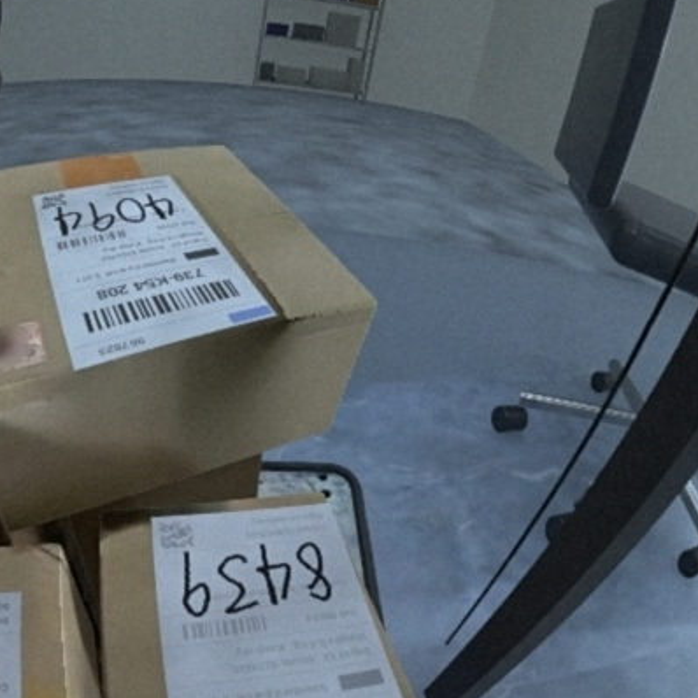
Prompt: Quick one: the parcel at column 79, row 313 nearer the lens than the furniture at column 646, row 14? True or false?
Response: true

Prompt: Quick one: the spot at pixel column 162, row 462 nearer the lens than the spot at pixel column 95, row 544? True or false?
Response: true

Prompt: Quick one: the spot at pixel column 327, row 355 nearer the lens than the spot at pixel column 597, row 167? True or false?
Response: true

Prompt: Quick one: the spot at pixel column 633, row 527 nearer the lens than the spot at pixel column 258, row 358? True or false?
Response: false

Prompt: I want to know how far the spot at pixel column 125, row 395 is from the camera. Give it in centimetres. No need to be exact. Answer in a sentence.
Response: The spot at pixel column 125, row 395 is at a depth of 18 centimeters.

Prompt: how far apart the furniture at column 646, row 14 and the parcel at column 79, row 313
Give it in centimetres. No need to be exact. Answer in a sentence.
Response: The furniture at column 646, row 14 and the parcel at column 79, row 313 sit about 72 centimeters from each other.

